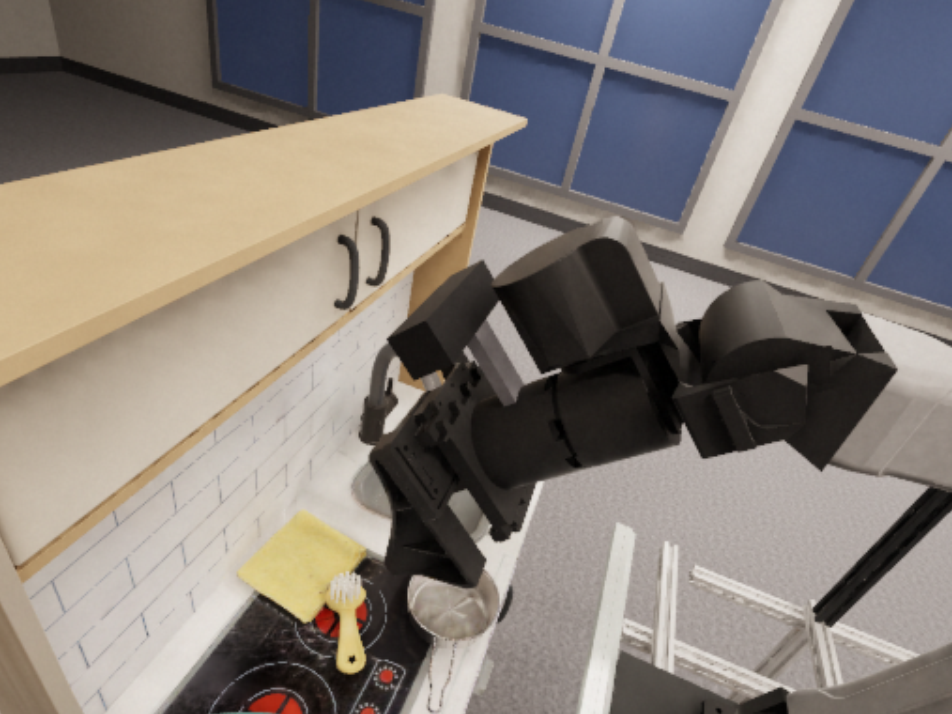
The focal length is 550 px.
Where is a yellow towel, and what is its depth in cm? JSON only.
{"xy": [293, 558], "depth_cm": 60.0}
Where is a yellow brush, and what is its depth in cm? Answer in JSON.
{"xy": [344, 600], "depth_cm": 55.4}
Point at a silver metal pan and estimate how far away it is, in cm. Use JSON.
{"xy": [451, 605], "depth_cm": 59.8}
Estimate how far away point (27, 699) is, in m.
0.307
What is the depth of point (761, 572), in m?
1.597
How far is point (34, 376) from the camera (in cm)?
22.6
